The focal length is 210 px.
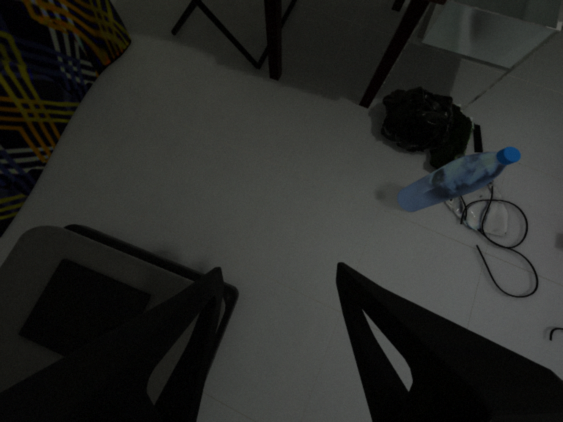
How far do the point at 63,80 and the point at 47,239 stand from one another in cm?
55.9

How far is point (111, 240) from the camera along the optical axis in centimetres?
52.3

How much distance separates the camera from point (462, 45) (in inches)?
20.39

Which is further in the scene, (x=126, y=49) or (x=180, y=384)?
(x=126, y=49)

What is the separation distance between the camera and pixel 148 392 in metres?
0.37

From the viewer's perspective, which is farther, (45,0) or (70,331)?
(45,0)

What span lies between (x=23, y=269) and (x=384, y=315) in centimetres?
65.9

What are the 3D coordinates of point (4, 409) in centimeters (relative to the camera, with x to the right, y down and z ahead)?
(-4.8, 3.5, 3.6)

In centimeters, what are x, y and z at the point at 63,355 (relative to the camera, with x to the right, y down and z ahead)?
(-39.7, 26.4, 37.5)

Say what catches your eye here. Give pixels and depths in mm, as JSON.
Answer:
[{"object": "blue capped water bottle", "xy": [485, 170], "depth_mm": 386}, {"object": "folding camp stool", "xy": [240, 47], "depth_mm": 699}, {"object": "clear bag", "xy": [480, 212], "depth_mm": 628}, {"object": "dark plastic bag", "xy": [405, 110], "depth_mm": 588}]

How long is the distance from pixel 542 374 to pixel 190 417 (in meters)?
0.10

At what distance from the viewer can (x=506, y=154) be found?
1.165 feet

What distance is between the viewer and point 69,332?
1.253 feet

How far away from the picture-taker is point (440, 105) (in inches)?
23.04

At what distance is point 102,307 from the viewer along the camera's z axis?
0.39m

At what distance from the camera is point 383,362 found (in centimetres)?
8.2

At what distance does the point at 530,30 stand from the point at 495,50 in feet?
0.19

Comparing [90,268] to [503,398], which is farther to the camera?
[90,268]
